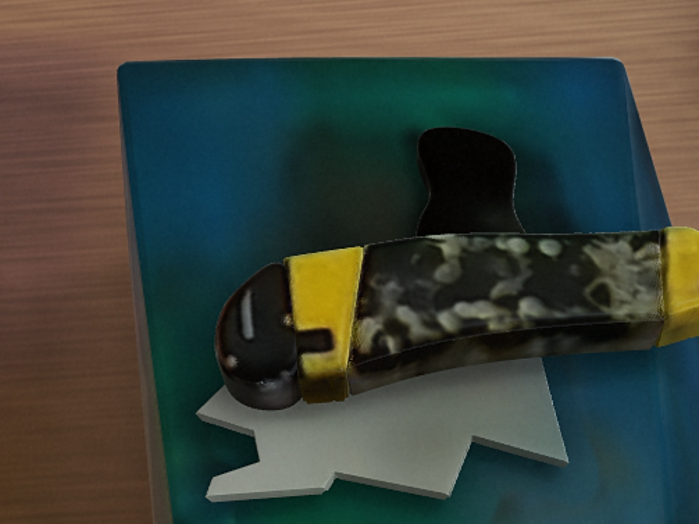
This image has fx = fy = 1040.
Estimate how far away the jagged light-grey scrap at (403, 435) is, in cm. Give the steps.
True size: about 8.2 cm
Edge pixels: (257, 449), (557, 422)
Apparent size = sqrt((557 - 257)^2 + (449 - 422)^2) = 301 px
Distance = focal length * true size / apparent size = 1040 * 8.2 / 301 = 28.3 cm
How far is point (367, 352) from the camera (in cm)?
27.8
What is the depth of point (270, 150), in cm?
35.7
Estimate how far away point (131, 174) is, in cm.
35.1
